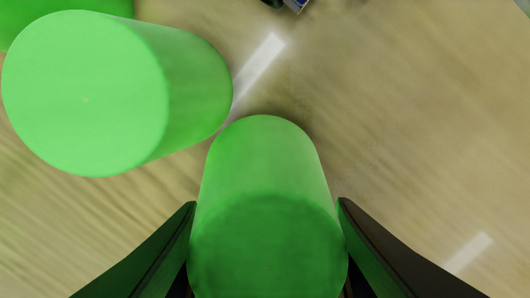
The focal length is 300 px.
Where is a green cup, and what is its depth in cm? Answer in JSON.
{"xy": [259, 185], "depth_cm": 7.7}
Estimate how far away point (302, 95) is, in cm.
16.1
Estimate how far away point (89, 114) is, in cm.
7.8
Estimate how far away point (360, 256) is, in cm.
7.4
